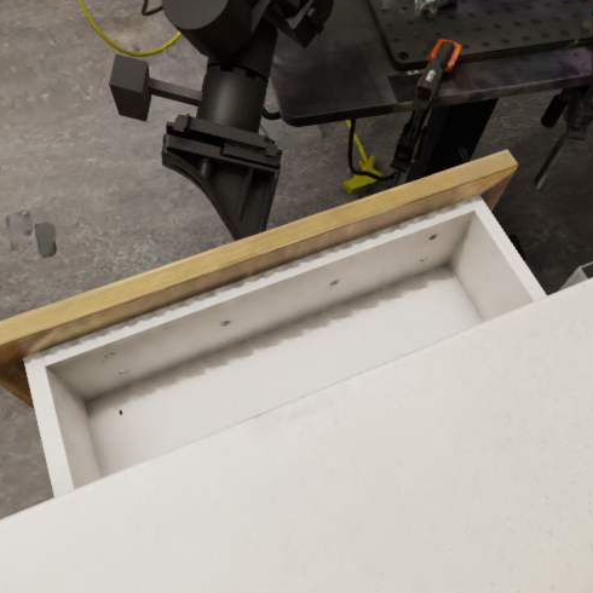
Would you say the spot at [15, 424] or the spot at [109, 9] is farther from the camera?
The spot at [109, 9].

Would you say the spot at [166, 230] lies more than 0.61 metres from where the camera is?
Yes.

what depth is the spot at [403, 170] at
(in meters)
0.70 metres.

